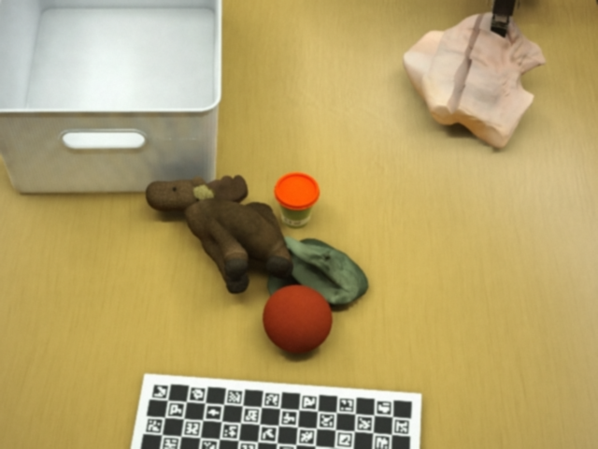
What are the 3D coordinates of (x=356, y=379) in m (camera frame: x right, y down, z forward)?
(0.066, 0.177, 1.216)

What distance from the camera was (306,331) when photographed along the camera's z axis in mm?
1189

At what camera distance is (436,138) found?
145.4cm

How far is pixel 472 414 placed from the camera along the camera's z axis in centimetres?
119.2

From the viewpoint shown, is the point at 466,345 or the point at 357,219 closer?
the point at 466,345

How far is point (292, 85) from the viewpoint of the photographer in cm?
150.9

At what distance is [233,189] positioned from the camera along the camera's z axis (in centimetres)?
131.4

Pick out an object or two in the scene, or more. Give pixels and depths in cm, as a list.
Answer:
- light peach folded cloth [443,74]: 142.0 cm
- red ball [305,311]: 119.1 cm

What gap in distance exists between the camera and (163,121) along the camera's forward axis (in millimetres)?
1262

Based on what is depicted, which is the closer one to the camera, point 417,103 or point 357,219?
point 357,219

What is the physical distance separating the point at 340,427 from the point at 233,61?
60.4cm

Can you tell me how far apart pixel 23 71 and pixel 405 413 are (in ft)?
2.310

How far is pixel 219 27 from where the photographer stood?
1.338 meters

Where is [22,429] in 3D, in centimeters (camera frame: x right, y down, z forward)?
(-30.3, 22.5, 116.3)

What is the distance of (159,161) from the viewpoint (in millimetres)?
1324

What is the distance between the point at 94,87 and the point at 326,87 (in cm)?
32.6

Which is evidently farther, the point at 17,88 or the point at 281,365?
the point at 17,88

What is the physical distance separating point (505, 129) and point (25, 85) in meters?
0.658
